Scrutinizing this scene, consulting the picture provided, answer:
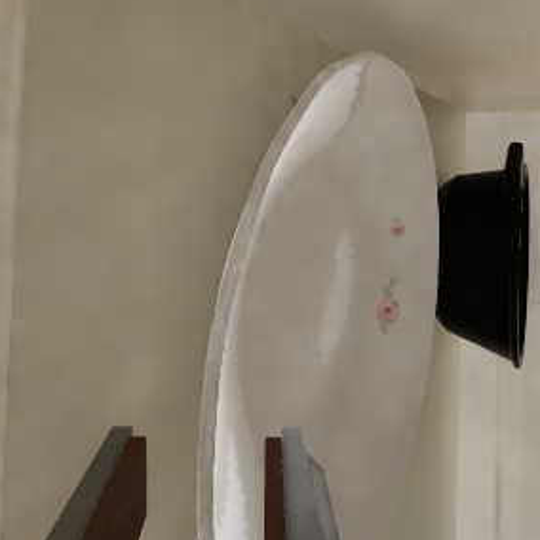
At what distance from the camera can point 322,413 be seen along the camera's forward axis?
0.200 m

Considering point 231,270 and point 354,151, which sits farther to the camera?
point 354,151

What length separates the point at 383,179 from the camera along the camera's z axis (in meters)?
0.202

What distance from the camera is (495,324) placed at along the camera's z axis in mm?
333

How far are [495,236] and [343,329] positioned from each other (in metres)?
0.176

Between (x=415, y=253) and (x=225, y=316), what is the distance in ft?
0.564

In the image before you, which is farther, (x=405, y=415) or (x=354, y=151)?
(x=405, y=415)

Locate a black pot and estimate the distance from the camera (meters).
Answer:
[483,259], 0.319 meters

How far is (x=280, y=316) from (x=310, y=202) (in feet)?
0.147

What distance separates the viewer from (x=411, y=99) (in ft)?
0.550

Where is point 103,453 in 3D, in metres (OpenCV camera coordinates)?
(-0.028, 0.029, 0.083)

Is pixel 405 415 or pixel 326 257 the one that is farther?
pixel 405 415

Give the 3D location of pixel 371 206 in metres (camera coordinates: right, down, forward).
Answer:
(0.053, -0.035, 0.209)

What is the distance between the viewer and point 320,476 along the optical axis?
14.6cm

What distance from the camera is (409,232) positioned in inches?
8.86

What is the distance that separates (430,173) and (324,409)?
0.123m

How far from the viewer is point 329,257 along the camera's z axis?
0.617 feet

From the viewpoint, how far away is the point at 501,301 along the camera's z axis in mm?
319
